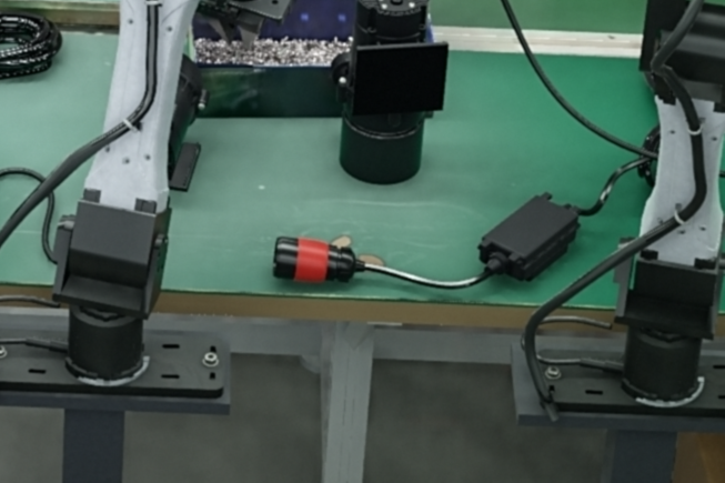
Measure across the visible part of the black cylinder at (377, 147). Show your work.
Actual size ~ 7.4 cm
Edges: (339, 144), (421, 152)
Size in pixels = sqrt((421 - 339)**2 + (152 - 144)**2) = 82 px
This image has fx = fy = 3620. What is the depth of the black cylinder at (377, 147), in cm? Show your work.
Depth = focal length * actual size / size in pixels = 3620 * 7.4 / 82 = 326.7 cm
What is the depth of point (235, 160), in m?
3.283
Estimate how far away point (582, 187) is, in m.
3.267
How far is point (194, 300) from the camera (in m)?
3.125
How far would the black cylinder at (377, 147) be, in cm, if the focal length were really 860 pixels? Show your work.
Depth = focal length * actual size / size in pixels = 860 * 7.4 / 82 = 77.6 cm
